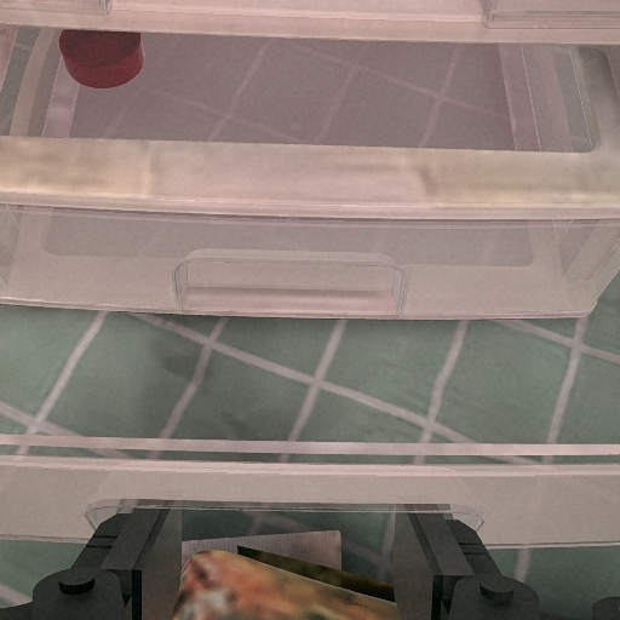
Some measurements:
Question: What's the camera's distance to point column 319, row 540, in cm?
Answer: Maybe 22.1 centimetres.

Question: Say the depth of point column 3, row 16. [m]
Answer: About 0.149 metres.

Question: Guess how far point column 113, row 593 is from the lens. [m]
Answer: It's about 0.105 metres away.

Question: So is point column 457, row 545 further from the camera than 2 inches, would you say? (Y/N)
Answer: Y

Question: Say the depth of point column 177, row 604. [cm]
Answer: 16.9 centimetres, roughly.

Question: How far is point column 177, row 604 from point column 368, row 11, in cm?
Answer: roughly 13.5 centimetres

